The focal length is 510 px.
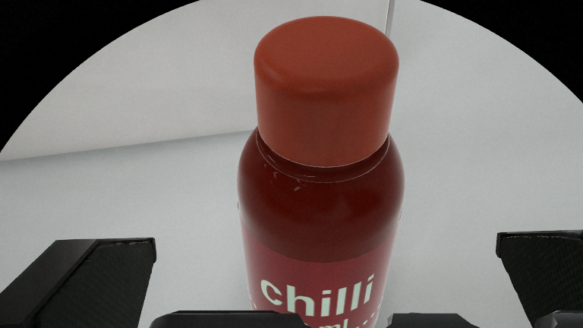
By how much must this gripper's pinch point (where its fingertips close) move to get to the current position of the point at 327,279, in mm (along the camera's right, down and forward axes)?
(0, 9, 10)

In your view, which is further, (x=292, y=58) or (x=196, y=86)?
(x=196, y=86)

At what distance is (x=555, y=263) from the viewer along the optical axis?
0.088m

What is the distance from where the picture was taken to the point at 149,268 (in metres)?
0.107

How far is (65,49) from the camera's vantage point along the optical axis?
16 millimetres

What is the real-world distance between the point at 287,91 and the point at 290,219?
0.031 metres

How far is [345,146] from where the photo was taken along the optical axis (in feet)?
0.340

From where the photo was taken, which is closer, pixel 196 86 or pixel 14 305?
pixel 14 305

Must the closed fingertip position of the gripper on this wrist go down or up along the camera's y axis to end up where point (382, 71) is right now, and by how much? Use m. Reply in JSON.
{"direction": "up", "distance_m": 0.037}

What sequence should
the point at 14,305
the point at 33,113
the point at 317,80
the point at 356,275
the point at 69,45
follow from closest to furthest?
1. the point at 69,45
2. the point at 14,305
3. the point at 317,80
4. the point at 356,275
5. the point at 33,113

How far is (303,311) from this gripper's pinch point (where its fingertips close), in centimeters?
3.0

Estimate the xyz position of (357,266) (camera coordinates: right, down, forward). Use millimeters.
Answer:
(16, 25, 123)

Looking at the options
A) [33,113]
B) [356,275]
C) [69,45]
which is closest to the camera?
[69,45]

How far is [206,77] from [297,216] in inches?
4.56

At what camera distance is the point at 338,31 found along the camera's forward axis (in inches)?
4.28

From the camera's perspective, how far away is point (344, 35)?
10.7cm

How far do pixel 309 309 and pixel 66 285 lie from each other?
0.078 meters

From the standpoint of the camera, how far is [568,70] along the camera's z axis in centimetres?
1.6

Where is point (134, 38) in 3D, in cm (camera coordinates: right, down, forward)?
(-6.0, -4.8, 19.3)

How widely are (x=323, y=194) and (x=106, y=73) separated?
0.129 metres

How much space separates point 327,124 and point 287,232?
0.030m

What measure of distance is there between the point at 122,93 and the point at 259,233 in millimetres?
116

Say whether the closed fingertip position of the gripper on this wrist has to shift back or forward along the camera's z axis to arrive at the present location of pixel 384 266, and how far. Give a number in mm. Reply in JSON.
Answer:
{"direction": "forward", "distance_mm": 21}

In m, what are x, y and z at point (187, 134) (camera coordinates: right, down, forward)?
(-0.047, -0.014, 0.230)

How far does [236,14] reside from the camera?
0.637 feet

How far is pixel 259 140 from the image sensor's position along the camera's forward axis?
0.118 metres
